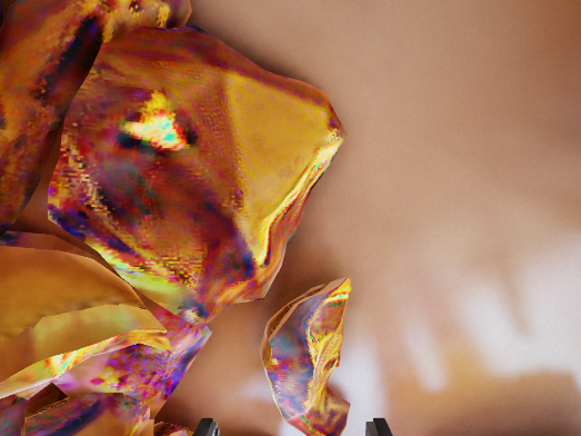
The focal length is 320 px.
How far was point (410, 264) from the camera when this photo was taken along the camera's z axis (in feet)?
0.438

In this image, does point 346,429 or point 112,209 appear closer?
point 112,209

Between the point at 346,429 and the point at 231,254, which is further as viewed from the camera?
the point at 346,429

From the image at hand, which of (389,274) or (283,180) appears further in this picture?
(389,274)

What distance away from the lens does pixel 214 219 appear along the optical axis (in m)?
0.092

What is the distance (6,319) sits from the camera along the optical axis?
7.5 cm

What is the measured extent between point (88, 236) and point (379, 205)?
0.096 metres

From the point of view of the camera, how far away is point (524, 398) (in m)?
0.162

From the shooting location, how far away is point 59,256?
0.356 ft

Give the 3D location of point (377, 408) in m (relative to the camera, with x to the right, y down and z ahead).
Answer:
(0.049, 0.107, 0.174)

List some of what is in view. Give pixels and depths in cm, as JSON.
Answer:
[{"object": "crumpled gold foil", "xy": [296, 330], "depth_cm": 12.2}]

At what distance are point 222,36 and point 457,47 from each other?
7.2 centimetres

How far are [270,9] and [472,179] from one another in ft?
0.289

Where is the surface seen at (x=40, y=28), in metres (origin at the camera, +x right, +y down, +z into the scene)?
(-0.068, -0.051, 0.093)

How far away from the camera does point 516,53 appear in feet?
0.327

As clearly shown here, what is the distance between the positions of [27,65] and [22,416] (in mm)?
163

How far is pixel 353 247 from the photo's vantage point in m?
0.132

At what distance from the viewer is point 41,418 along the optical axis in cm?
14.7
